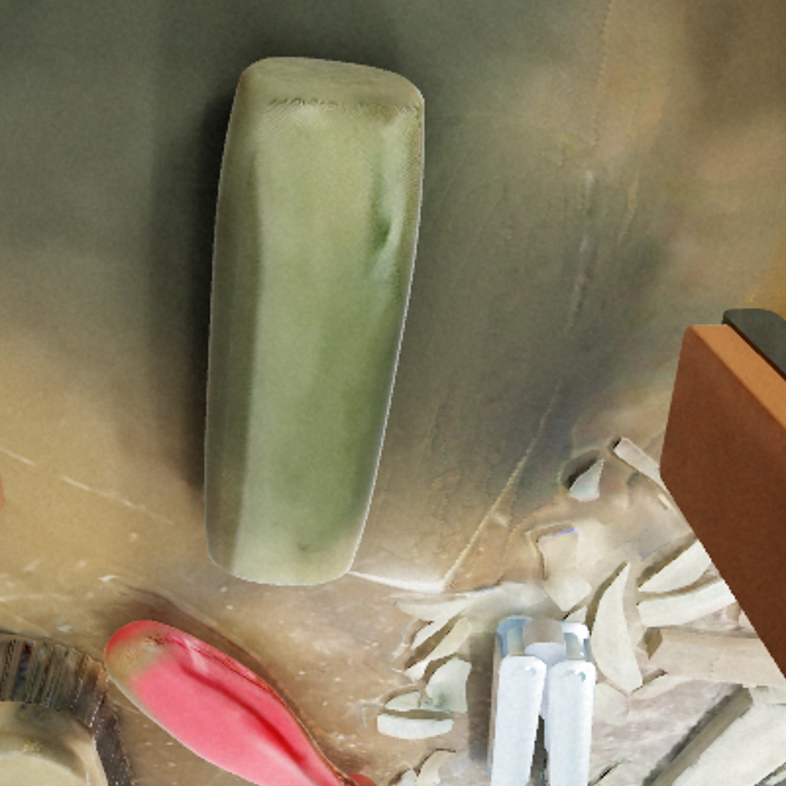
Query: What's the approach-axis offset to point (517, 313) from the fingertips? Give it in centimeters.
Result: 10.9 centimeters
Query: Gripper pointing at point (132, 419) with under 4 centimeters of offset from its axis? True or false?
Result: false
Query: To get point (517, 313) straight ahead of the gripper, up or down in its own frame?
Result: down
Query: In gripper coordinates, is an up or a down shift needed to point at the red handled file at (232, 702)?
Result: down
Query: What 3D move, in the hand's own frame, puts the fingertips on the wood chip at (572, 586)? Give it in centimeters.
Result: right: 7.0 centimeters; down: 12.7 centimeters; forward: 12.5 centimeters
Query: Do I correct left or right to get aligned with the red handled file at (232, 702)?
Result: left
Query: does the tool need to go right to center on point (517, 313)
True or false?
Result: true
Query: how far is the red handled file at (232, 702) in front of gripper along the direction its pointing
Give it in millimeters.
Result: 114 millimeters
